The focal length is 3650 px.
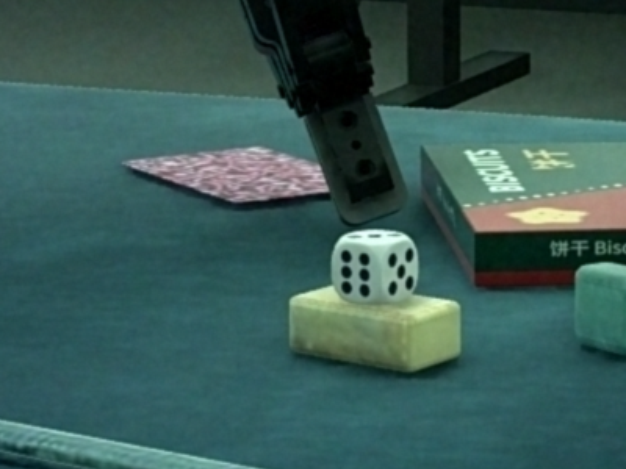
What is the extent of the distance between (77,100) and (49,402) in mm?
465

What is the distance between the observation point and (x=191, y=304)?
3.493 ft

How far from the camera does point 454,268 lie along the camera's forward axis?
110.8cm

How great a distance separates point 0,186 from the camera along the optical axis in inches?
48.90

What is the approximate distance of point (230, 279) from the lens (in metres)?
1.097

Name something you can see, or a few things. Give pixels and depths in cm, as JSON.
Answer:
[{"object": "white die", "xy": [370, 255], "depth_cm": 98.1}, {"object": "cream block", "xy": [343, 332], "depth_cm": 98.8}, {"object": "mottled pink card", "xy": [244, 169], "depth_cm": 125.3}]

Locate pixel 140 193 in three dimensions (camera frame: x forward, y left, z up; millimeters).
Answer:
(1229, 58, 14)

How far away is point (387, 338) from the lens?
3.211ft

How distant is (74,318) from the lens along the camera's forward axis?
3.441ft

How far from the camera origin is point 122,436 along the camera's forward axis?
92.0 centimetres

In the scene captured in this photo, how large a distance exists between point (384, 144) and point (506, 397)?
0.205m

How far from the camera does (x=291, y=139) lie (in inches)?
52.06

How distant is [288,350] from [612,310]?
0.296 ft

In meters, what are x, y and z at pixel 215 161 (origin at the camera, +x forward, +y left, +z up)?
(1.267, 0.034, 0.025)
